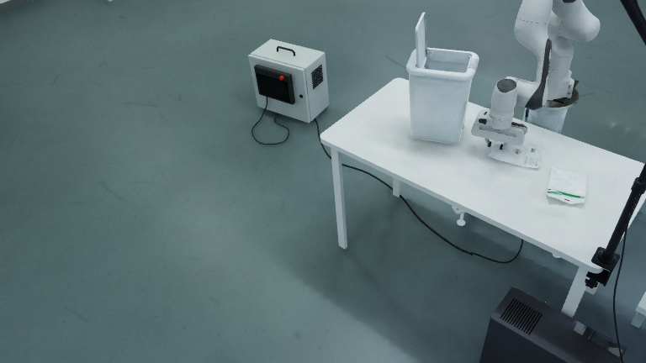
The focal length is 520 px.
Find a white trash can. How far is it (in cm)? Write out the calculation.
Position in the image: (444, 87)
Edge pixels: (408, 73), (470, 87)
Size in the image = √((470 - 408)² + (87 - 73)²) = 64 px
True size ≈ 23.9 cm
Depth = focal length × true size / size in the image = 520 × 23.9 / 64 = 194.2 cm
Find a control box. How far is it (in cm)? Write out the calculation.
Position in the image: (279, 83)
Edge pixels: (255, 92), (328, 89)
Size in the image = √((328 - 255)² + (92 - 89)²) = 73 px
True size ≈ 52.1 cm
Depth = focal length × true size / size in the image = 520 × 52.1 / 73 = 371.1 cm
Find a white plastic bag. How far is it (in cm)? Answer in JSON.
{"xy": [560, 185], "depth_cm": 189.2}
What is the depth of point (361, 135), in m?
2.23
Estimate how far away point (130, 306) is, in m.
2.57
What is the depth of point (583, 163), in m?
1.99
